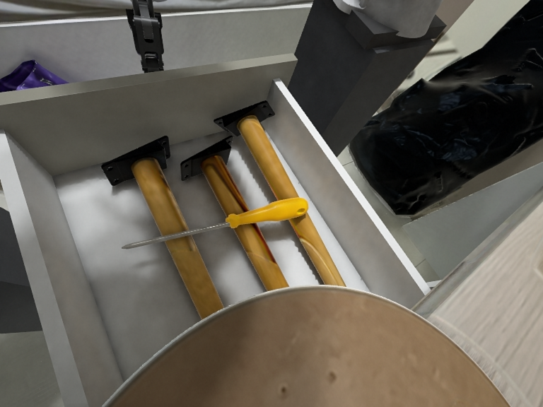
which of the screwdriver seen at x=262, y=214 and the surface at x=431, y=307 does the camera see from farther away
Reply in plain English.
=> The screwdriver seen at x=262, y=214 is more distant.
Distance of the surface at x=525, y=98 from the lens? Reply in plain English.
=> 728 millimetres from the camera.
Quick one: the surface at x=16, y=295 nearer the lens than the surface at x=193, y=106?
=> no
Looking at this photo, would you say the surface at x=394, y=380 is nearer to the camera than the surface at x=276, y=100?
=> yes
